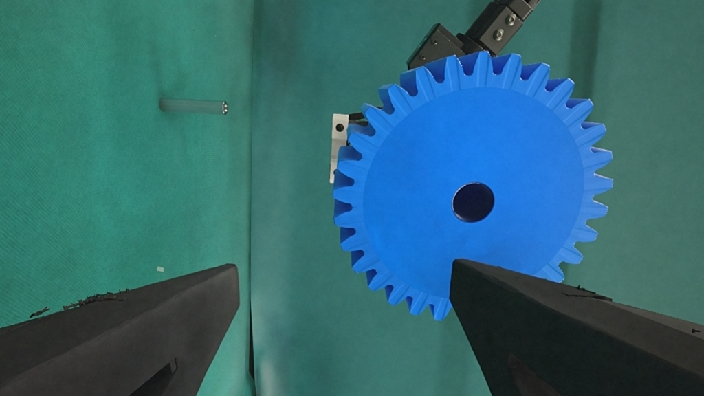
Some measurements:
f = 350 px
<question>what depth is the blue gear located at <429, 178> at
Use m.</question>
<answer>About 0.118 meters.</answer>
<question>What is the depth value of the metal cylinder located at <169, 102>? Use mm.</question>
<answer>About 291 millimeters.</answer>
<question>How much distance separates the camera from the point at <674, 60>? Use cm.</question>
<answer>About 60.4 centimeters.</answer>
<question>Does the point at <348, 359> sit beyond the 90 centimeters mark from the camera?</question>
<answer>No.</answer>
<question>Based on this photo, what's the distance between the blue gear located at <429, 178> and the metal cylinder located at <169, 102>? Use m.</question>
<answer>About 0.259 meters.</answer>
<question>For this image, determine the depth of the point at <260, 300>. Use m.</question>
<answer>About 0.607 meters.</answer>
